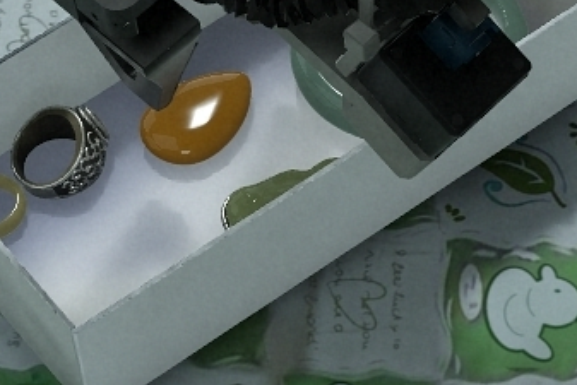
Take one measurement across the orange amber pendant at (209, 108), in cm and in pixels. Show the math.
Real size ≈ 3.8 cm
Edge pixels: (152, 153), (249, 79)
Size in pixels = √((249 - 152)² + (153 - 79)²) = 122 px
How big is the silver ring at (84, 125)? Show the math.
Real size ≈ 2.8 cm
Edge pixels: (10, 151), (106, 151)
Size in pixels = 106 - 10 = 96 px
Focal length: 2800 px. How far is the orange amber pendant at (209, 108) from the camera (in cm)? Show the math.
Distance = focal length × real size / size in pixels = 2800 × 3.8 / 122 = 87.2 cm
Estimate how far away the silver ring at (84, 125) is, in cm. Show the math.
Distance = focal length × real size / size in pixels = 2800 × 2.8 / 96 = 81.7 cm
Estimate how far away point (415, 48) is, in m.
0.684
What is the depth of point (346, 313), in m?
0.798
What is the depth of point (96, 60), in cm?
83.0
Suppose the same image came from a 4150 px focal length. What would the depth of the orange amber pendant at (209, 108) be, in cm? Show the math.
Distance = focal length × real size / size in pixels = 4150 × 3.8 / 122 = 129.3 cm
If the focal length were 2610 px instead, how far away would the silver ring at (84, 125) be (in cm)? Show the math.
Distance = focal length × real size / size in pixels = 2610 × 2.8 / 96 = 76.1 cm
